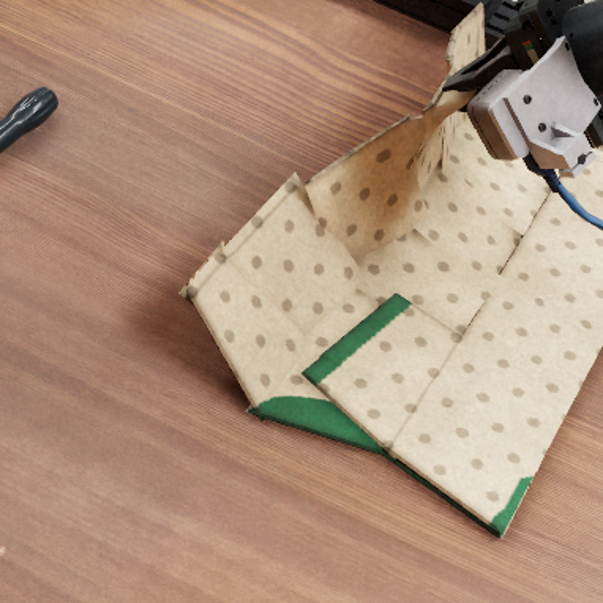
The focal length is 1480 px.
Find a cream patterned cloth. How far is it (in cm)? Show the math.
Pixel: (397, 240)
Edges: (326, 167), (561, 424)
Apparent size = sqrt((561 - 326)^2 + (424 - 167)^2) = 348 px
Actual size ≈ 22.4 cm
Depth = focal length * actual size / apparent size = 1480 * 22.4 / 348 = 95.3 cm
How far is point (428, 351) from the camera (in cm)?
96.7
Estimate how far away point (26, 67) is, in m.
1.094
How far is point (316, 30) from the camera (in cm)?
120.7
